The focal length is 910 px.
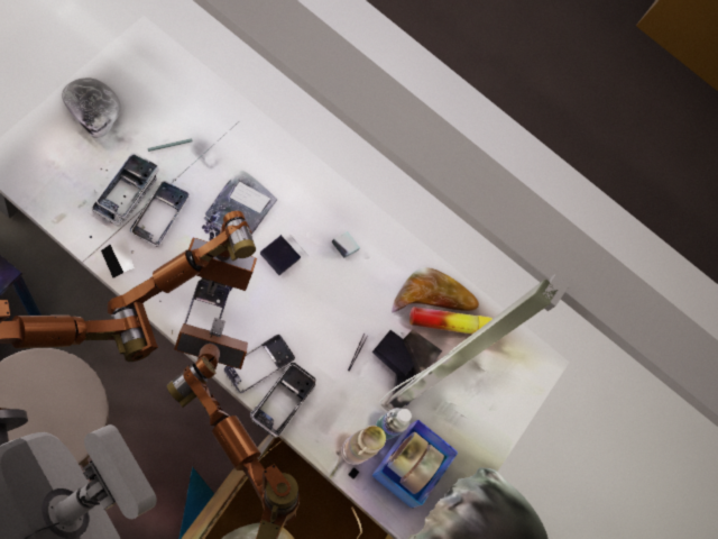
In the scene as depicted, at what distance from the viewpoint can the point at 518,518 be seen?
209.4 cm

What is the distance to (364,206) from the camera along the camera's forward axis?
2.499 m

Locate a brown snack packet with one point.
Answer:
[429,285]

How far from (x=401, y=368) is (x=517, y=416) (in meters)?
0.351

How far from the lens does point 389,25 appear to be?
273.1 centimetres

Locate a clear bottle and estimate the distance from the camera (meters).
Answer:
(366, 446), 2.074 meters

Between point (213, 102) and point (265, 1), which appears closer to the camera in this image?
point (265, 1)

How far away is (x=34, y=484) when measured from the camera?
1541 mm

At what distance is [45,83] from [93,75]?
125 millimetres

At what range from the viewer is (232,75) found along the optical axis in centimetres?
253.6

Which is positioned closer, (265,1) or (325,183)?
(265,1)

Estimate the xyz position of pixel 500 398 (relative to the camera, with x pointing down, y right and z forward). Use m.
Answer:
(0.340, 0.375, 2.405)

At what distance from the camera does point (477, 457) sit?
233.2cm

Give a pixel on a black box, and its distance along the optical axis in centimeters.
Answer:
[282,262], 235.9 centimeters

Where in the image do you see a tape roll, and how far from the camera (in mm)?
(410, 456), 2176 mm

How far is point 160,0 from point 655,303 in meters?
1.673

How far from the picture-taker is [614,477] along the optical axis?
2.408 meters

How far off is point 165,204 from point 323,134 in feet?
1.616

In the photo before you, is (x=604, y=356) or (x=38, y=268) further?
(x=38, y=268)

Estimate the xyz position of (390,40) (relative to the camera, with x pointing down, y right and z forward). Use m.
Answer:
(-0.681, 0.095, 2.712)

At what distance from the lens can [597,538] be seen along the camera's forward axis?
233.8 centimetres
